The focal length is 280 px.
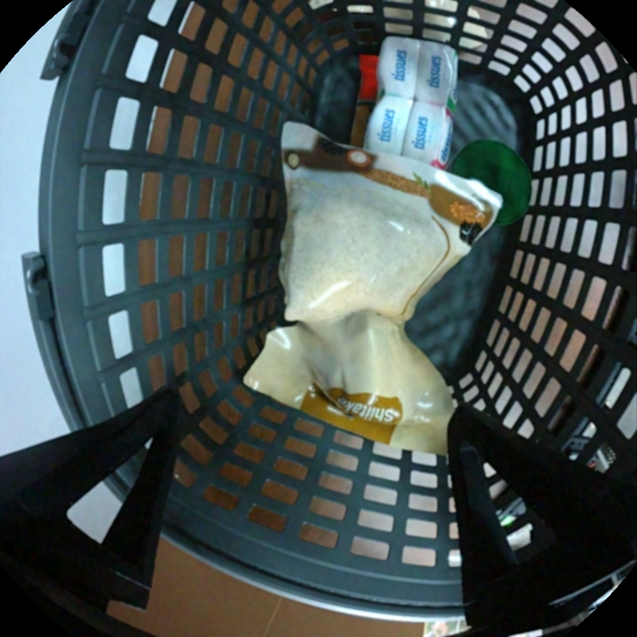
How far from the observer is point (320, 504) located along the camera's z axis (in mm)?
484

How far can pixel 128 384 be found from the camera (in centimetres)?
44.6

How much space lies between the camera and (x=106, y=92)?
6.4 centimetres

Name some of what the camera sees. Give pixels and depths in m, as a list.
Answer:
- grey plastic basket (66, 195): 0.072 m

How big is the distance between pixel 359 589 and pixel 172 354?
19.2 centimetres

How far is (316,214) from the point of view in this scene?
0.422 feet

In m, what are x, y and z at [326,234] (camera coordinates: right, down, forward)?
(0.004, -0.040, 0.126)

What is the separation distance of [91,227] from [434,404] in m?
0.21

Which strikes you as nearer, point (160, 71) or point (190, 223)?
point (160, 71)

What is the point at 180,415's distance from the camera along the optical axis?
0.286 feet

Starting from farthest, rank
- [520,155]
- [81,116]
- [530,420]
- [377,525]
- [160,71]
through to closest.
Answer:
[377,525] > [520,155] > [530,420] > [160,71] > [81,116]

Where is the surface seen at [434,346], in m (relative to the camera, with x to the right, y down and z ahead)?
(0.130, 0.031, 0.291)

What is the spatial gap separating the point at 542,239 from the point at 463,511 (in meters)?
0.22

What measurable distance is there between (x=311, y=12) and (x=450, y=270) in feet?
0.93

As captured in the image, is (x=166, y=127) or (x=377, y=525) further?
(x=377, y=525)

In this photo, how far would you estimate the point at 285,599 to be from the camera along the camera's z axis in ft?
1.45

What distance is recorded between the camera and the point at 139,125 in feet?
0.29

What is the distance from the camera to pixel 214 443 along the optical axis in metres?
0.19
